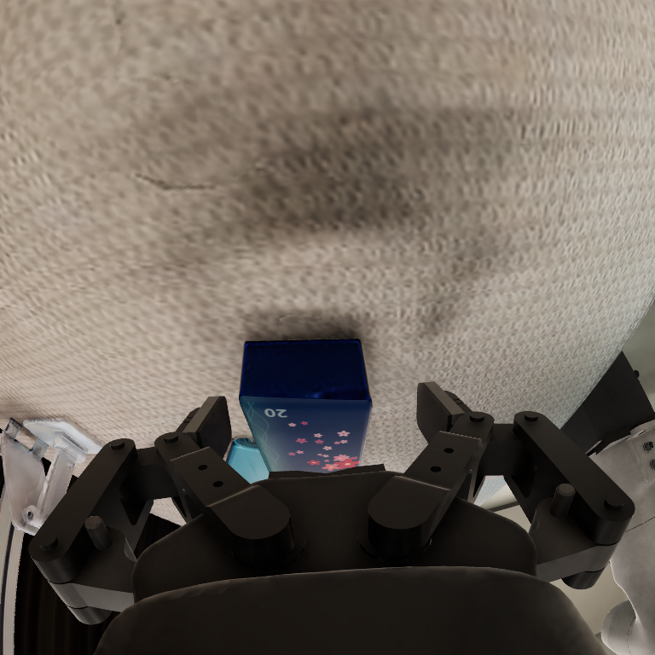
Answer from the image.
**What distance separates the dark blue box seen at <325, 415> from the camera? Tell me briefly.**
Around 13.8 cm.

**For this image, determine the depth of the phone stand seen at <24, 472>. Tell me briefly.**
I'd estimate 20.5 cm.

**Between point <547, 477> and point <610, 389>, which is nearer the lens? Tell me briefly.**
Point <547, 477>, it seems.

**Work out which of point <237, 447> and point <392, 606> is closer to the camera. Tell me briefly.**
That's point <392, 606>.

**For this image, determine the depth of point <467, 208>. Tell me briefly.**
I'd say 10.7 cm.

